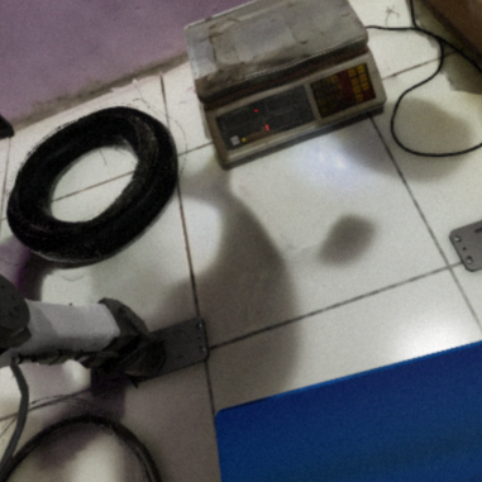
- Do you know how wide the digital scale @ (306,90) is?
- 115 mm
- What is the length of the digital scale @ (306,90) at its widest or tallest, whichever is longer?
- 339 mm
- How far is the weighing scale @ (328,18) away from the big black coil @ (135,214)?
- 518 mm
